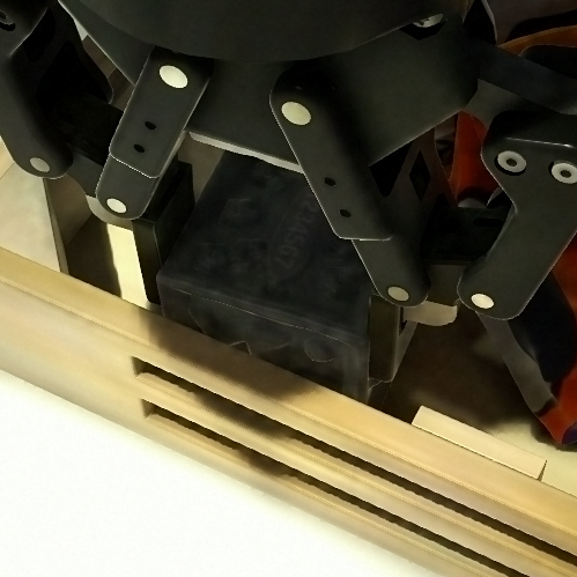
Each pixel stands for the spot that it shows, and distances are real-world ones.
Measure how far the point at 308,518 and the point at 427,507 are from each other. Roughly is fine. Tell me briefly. Around 4 cm, point to point.
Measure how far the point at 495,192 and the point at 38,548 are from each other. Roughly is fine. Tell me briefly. Around 15 cm, point to point.
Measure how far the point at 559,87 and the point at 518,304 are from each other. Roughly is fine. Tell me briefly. Around 5 cm, point to point.
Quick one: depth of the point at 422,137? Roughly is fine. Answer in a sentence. The depth is 28 cm.
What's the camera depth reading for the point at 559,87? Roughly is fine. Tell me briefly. 25 cm.
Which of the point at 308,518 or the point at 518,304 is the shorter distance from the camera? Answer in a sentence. The nearer one is the point at 518,304.
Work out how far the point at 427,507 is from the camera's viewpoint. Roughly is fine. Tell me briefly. Close to 31 cm.
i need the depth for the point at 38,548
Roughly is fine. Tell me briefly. Close to 34 cm.
